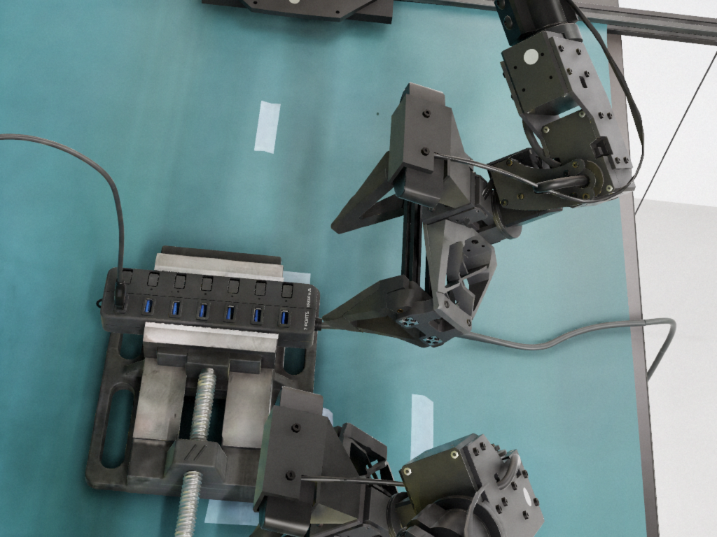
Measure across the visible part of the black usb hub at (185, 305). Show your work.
True size ≈ 16.5 cm
Edge pixels: (100, 298), (315, 316)
Size in pixels = √((315 − 100)² + (316 − 298)²) = 216 px
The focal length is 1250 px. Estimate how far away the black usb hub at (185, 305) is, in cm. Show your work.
Distance from the camera = focal length × true size ÷ size in pixels = 1250 × 16.5 ÷ 216 = 95.5 cm
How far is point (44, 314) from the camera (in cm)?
101.1
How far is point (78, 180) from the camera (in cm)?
108.8
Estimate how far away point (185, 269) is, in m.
0.98
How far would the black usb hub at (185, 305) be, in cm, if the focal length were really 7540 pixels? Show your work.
Distance from the camera = focal length × true size ÷ size in pixels = 7540 × 16.5 ÷ 216 = 576.0 cm
